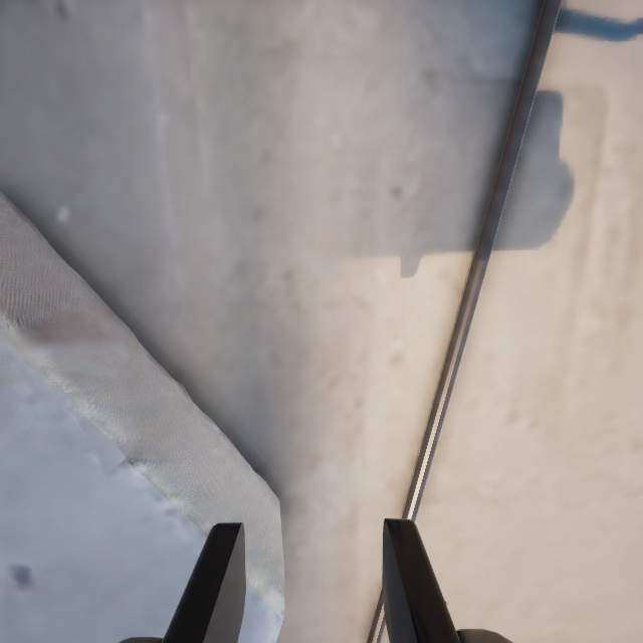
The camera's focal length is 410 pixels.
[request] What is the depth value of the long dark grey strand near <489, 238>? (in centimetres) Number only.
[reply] 19.0
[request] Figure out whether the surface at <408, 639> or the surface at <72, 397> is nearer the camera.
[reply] surface at <408, 639>
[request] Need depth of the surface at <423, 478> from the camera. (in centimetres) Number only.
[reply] 21.1
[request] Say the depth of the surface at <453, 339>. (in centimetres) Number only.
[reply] 20.0
